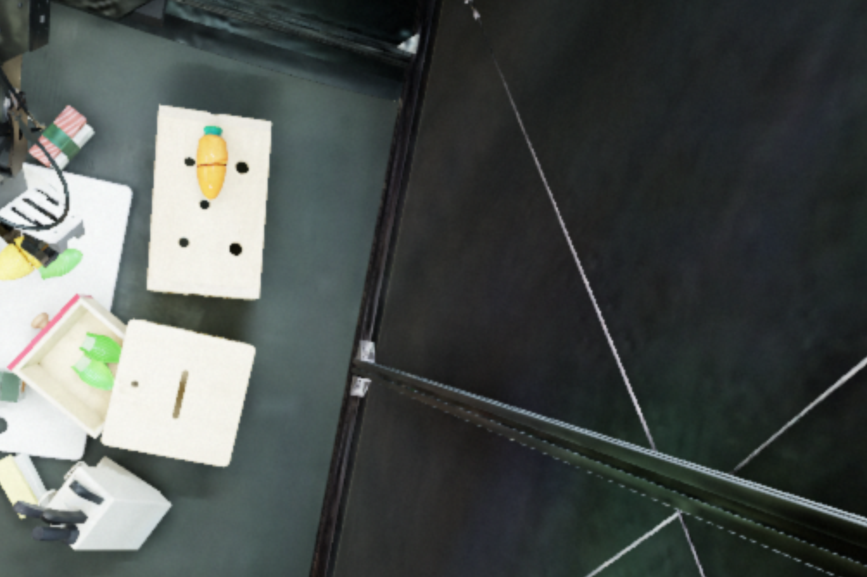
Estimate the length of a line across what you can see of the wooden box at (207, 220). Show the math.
Real size: about 20.6 cm
Edge pixels: (202, 295), (215, 115)
Size in the image = sqrt((215 - 202)^2 + (295 - 115)^2) = 180 px
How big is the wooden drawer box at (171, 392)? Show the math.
Real size: about 15.0 cm
Edge pixels: (115, 380), (241, 409)
Size in the image = sqrt((241 - 115)^2 + (409 - 380)^2) = 129 px
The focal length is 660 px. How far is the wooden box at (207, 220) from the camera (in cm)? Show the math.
Depth = focal length * real size / size in the image = 660 * 20.6 / 180 = 75.5 cm
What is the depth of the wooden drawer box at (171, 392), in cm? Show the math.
Depth = focal length * real size / size in the image = 660 * 15.0 / 129 = 76.7 cm
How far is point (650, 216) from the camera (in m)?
0.392
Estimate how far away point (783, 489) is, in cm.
27.7
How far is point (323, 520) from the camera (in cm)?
93.0
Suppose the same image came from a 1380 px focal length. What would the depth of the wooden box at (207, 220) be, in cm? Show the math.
Depth = focal length * real size / size in the image = 1380 * 20.6 / 180 = 157.9 cm
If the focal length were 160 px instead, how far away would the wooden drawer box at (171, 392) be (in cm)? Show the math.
Depth = focal length * real size / size in the image = 160 * 15.0 / 129 = 18.6 cm
